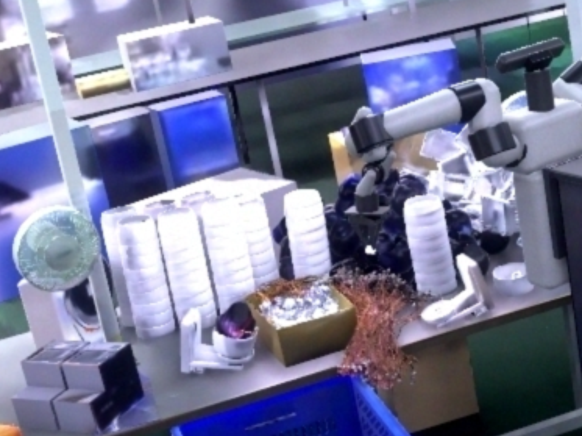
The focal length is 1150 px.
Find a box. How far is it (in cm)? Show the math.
Location: (88, 397)
Edges: (26, 384), (143, 389)
Span in the image = √((143 − 26)² + (389 − 384)²) = 117 px
Real span ≈ 28.3 cm
Distance = focal length × real span ÷ span in the image = 1150 × 28.3 ÷ 117 = 278.2 cm
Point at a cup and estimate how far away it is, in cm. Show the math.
Location: (303, 208)
Edges: (283, 203), (322, 203)
Span in the image = 322 − 283 = 39 px
Real span ≈ 10.7 cm
Distance = focal length × real span ÷ span in the image = 1150 × 10.7 ÷ 39 = 315.5 cm
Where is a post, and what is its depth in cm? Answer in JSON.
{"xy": [58, 133], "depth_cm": 280.5}
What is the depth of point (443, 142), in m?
3.605
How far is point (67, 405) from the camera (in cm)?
265.6
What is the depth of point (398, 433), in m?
2.477
